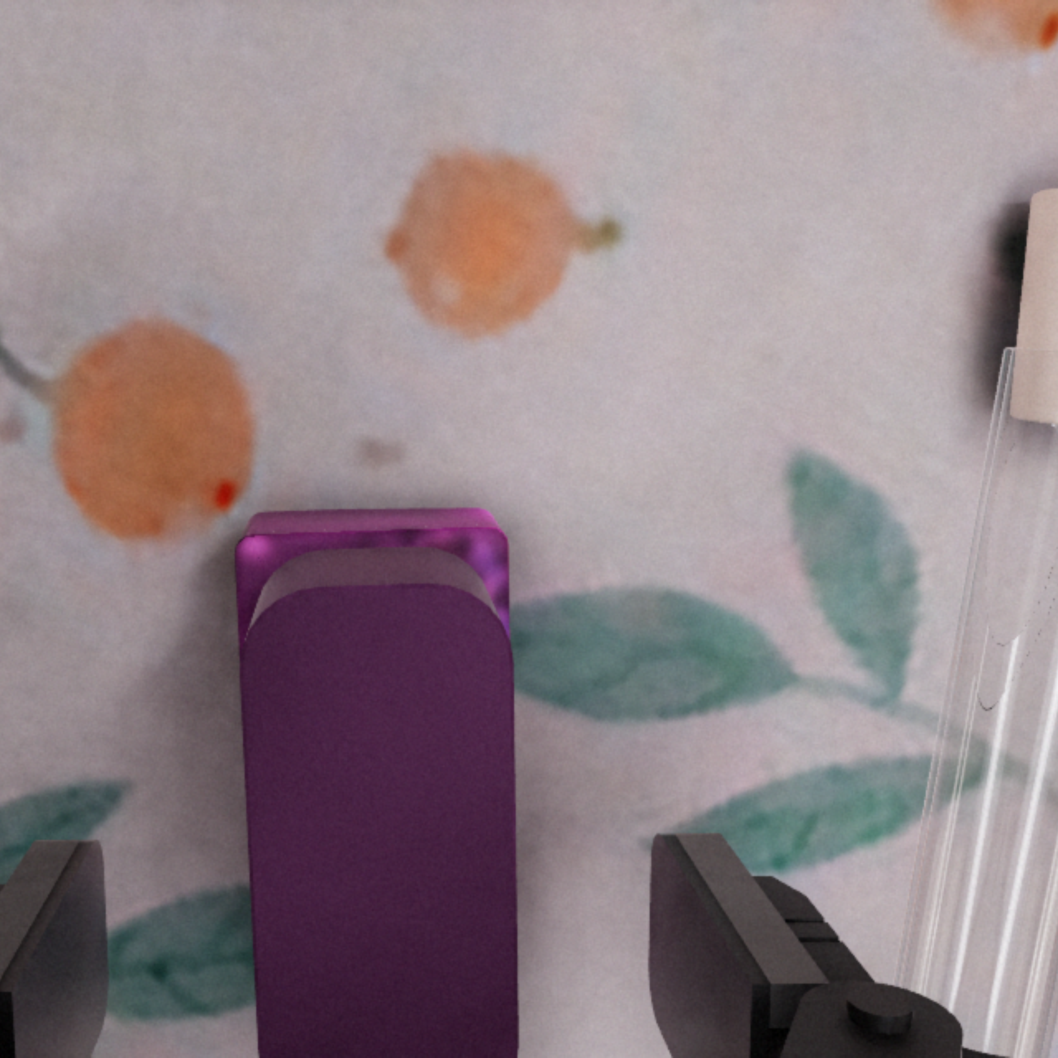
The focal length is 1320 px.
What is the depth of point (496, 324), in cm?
17.0
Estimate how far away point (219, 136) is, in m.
0.17
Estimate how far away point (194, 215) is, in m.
0.17
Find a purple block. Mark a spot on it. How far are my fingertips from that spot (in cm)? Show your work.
Where the fingertips would meet: pixel (377, 921), depth ~ 14.9 cm
Purple block: pixel (372, 939), depth ~ 14.1 cm
Ahead = object depth - fingertip depth = 14.1 - 14.9 = -0.8 cm
Right of the fingertips ~ -0.1 cm
Down from the fingertips ~ -0.1 cm
Total distance = sqrt(ahead**2 + right**2 + down**2) = sqrt((-0.8)**2 + (-0.1)**2 + (-0.1)**2) = 0.8 cm
